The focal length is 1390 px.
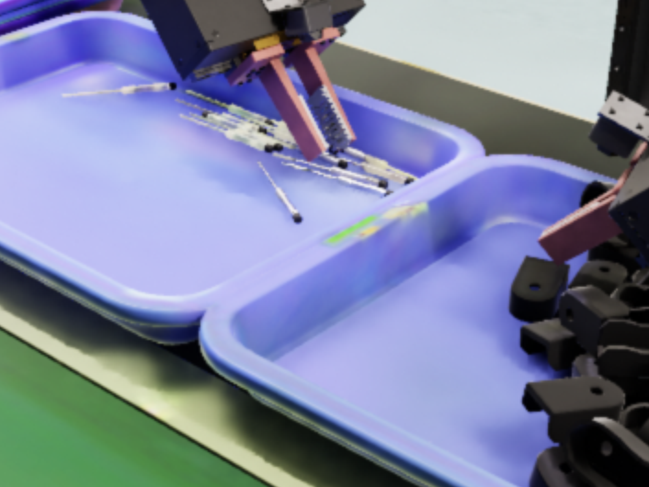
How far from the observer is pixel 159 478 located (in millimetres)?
682

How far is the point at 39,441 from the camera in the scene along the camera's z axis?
70.6 cm

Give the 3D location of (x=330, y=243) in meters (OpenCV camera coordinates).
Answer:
(0.003, 0.000, 0.803)

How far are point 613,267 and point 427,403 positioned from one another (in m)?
0.167

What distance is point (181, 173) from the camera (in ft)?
3.141

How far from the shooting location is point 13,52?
1073 mm

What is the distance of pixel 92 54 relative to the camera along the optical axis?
3.700ft

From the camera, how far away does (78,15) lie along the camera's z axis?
3.686ft

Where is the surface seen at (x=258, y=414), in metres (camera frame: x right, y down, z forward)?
(-0.035, 0.090, 0.723)

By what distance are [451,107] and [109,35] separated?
0.283 meters

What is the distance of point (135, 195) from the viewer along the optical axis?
926 mm

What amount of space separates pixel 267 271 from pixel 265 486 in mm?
141

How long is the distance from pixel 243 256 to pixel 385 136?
0.548ft

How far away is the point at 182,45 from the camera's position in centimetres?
91.2
